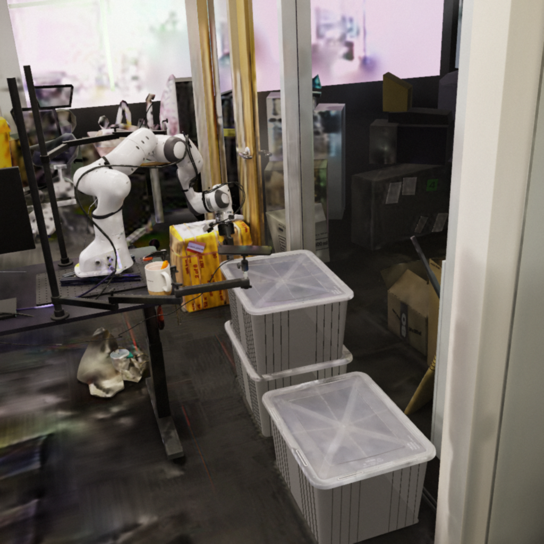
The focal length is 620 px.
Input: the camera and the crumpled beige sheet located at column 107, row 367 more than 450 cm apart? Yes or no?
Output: No
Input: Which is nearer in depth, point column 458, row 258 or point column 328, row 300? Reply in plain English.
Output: I'd say point column 458, row 258.
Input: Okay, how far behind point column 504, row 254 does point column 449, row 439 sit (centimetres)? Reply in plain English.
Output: Around 31 cm deeper.
